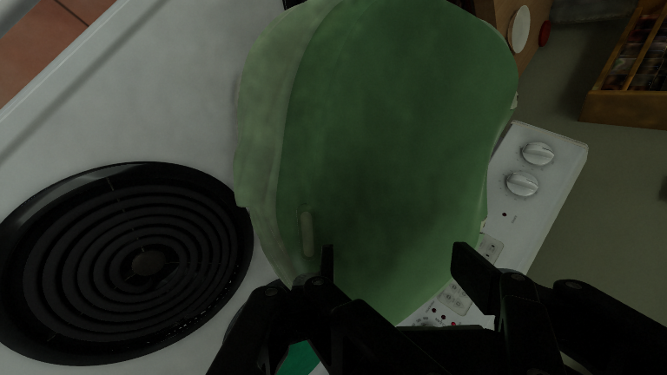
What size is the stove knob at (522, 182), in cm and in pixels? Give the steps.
True size: about 5.1 cm
Endpoints: (522, 171), (522, 197)
Size in the image = 197 - 171 = 26 px
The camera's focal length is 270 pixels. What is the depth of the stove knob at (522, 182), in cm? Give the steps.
Depth = focal length * true size / size in the image = 270 * 5.1 / 26 = 53.0 cm
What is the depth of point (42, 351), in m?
0.261
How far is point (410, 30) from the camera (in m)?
0.149
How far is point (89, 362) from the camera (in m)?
0.291
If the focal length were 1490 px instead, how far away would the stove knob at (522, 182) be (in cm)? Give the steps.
Depth = focal length * true size / size in the image = 1490 * 5.1 / 26 = 292.3 cm
